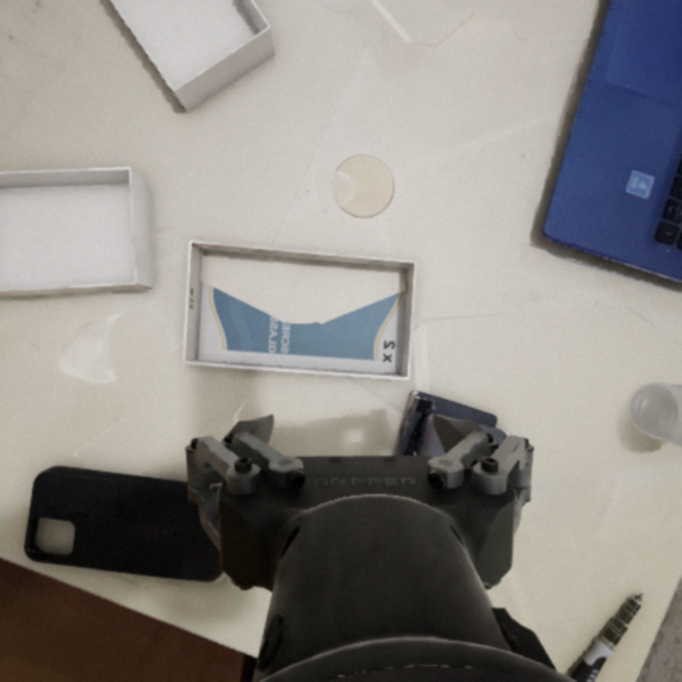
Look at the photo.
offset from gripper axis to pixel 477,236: 10.6 cm right, 12.1 cm up
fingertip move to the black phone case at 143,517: 15.9 cm left, 9.6 cm down, 4.3 cm forward
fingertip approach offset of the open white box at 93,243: 7.2 cm
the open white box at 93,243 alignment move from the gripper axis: 20.0 cm left, 11.4 cm up
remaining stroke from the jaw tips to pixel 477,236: 8.5 cm
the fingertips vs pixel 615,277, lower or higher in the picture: lower
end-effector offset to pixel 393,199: 3.6 cm right, 15.1 cm up, 8.6 cm forward
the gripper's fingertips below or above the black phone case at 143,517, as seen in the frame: above
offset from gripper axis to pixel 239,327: 8.8 cm left, 4.8 cm up
